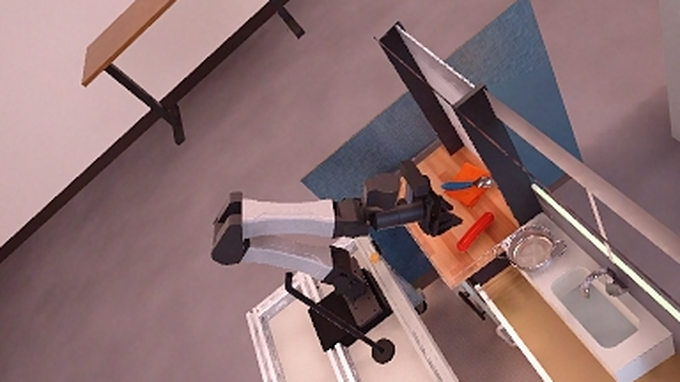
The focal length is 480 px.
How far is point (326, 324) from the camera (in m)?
1.203
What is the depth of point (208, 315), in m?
2.323
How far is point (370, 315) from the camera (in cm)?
112.8
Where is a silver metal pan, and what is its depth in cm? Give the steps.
Pixel: (526, 252)
Edge pixels: (511, 263), (552, 234)
Size in the image = sqrt((552 - 511)^2 + (263 - 234)^2) = 50 px
Real size ≈ 9.9 cm
Distance from the camera = focal length * real size / size in the image = 480 * 9.9 / 50 = 95.0 cm
